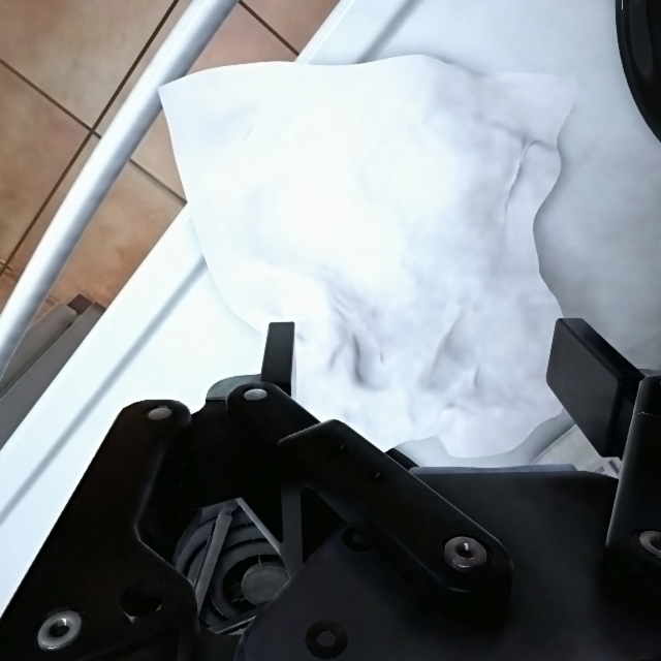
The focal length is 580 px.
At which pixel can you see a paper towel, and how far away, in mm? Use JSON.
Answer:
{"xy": [338, 231], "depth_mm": 261}

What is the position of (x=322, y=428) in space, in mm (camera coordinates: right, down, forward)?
(-1, 17, 98)

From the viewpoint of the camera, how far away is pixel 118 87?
3.516 ft

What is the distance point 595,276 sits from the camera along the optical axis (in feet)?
0.917

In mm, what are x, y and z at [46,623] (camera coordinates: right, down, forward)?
(-34, 35, 68)

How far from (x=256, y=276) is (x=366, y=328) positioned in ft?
0.190

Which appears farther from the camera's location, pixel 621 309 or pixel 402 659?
pixel 621 309

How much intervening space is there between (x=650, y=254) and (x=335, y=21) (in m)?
0.180

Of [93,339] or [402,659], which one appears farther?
[93,339]

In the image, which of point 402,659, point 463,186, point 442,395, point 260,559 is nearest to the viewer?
point 402,659

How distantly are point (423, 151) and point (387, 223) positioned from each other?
3.4 centimetres

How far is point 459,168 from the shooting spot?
23.5 centimetres

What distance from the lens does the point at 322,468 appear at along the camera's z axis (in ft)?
0.291

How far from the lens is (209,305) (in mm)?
281

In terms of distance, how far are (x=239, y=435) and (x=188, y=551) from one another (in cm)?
24.8

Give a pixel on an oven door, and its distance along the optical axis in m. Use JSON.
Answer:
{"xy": [34, 291], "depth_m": 0.342}

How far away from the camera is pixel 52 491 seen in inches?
12.74

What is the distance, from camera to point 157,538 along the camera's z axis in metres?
0.097

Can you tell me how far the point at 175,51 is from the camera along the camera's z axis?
0.955 ft
